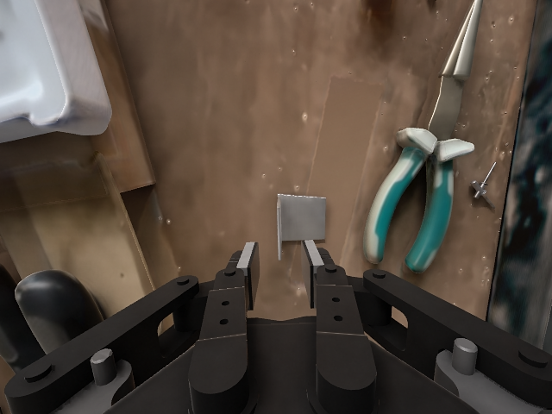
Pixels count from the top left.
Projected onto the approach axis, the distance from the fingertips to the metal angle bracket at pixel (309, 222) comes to 7 cm.
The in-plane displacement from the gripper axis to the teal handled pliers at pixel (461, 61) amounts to 12 cm to the right and 12 cm up.
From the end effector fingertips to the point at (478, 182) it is 18 cm.
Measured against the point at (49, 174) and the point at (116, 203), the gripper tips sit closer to the point at (116, 203).
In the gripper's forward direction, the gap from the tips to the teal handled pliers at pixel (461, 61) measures 5 cm.
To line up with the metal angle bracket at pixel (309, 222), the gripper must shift right.
